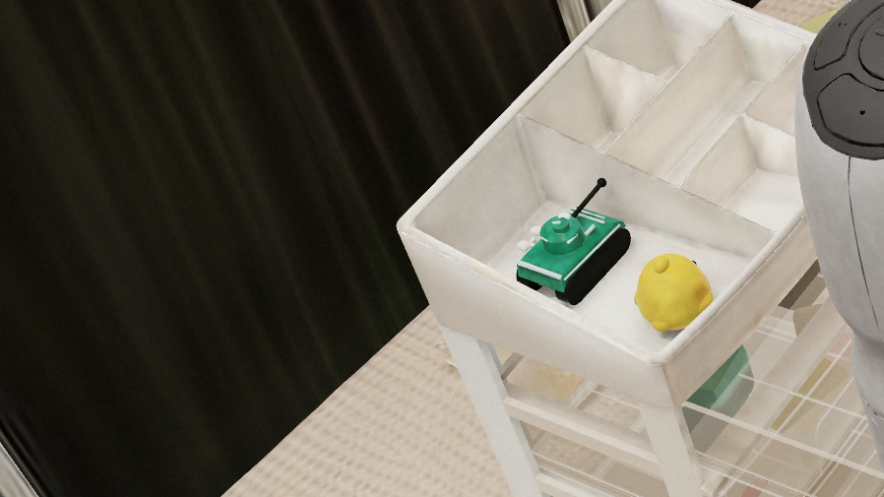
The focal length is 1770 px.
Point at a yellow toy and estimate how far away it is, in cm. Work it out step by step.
Position in the image: (669, 275)
Edges: (643, 318), (696, 265)
Size in pixels = √((696 − 643)² + (318 − 265)²) = 75 px
Physical size ≈ 3.4 cm
Distance = focal length × physical size ÷ size in pixels = 1770 × 3.4 ÷ 75 = 80.2 cm
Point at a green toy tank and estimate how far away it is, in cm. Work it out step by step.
Position in the image: (589, 236)
Edges: (549, 219), (607, 273)
Size in pixels = √((607 − 549)² + (273 − 219)²) = 79 px
Physical size ≈ 3.9 cm
Distance = focal length × physical size ÷ size in pixels = 1770 × 3.9 ÷ 79 = 87.4 cm
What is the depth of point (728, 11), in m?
0.901
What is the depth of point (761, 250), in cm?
79.7
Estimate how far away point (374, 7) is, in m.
1.122
